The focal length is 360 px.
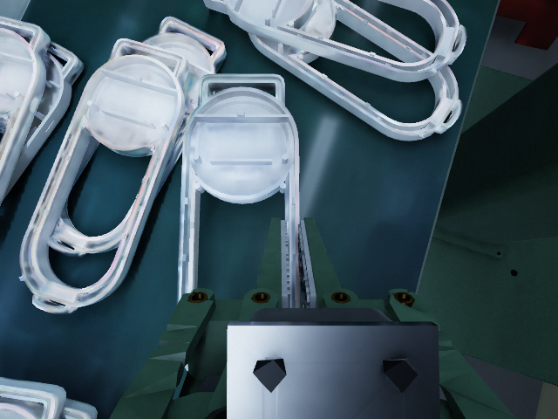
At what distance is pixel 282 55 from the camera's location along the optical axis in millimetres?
257

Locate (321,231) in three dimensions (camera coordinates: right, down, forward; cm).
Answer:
(2.8, 1.5, 24.4)

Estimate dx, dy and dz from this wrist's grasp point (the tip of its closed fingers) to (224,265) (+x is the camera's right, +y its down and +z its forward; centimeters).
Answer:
(-4.3, 2.1, 5.1)

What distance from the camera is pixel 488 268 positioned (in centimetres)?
65.6

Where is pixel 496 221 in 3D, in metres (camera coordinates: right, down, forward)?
(0.302, 0.016, 0.504)

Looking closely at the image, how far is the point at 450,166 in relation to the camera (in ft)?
0.822

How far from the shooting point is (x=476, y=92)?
2.323ft

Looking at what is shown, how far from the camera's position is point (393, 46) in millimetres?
255

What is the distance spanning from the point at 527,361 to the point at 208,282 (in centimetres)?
65.4

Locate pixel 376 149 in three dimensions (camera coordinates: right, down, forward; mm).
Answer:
(67, -41, 252)

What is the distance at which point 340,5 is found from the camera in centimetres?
25.3

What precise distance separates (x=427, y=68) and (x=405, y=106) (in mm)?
28

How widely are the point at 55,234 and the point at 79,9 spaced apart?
0.170 m

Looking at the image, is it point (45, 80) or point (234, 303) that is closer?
point (234, 303)

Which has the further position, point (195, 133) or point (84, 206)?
point (84, 206)

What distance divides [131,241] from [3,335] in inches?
4.37

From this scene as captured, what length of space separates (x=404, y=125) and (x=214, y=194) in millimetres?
135

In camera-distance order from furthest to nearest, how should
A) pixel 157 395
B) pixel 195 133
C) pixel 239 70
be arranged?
pixel 239 70, pixel 195 133, pixel 157 395

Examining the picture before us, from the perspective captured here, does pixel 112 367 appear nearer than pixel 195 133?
No

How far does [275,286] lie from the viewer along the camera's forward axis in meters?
0.129

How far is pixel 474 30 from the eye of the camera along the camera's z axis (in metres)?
0.266

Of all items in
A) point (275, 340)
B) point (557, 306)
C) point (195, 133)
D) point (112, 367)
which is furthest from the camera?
point (557, 306)

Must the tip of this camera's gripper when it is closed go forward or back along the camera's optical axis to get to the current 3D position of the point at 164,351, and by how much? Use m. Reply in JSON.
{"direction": "back", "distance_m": 0.097}

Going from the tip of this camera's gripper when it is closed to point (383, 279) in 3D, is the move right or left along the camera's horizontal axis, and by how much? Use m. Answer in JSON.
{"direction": "right", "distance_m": 0.061}

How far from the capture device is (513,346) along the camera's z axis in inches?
25.00

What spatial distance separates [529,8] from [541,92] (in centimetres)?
80.3

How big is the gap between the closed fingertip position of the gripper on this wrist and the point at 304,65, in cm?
12.9
